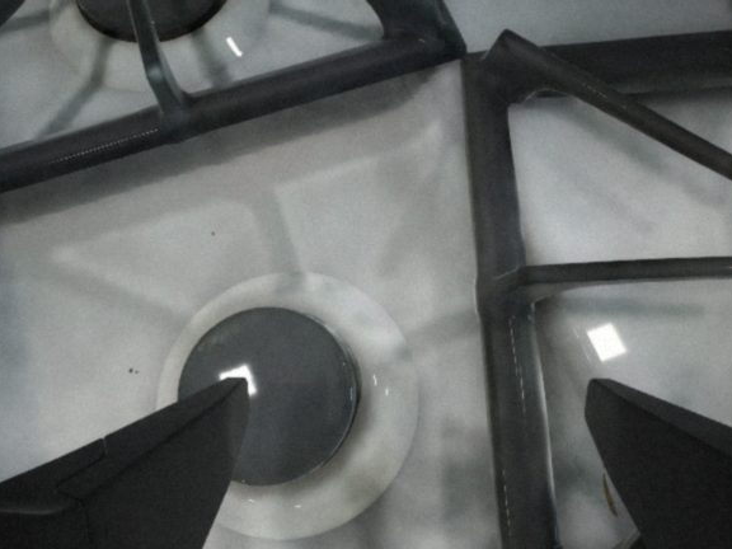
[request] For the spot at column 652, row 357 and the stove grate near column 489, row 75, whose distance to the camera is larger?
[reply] stove grate near column 489, row 75
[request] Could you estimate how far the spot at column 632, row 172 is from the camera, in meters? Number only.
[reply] 0.200
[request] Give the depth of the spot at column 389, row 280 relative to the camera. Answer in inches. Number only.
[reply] 8.4
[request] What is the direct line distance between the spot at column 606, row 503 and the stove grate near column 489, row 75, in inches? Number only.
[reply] 7.0
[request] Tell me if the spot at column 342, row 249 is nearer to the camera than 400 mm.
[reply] Yes
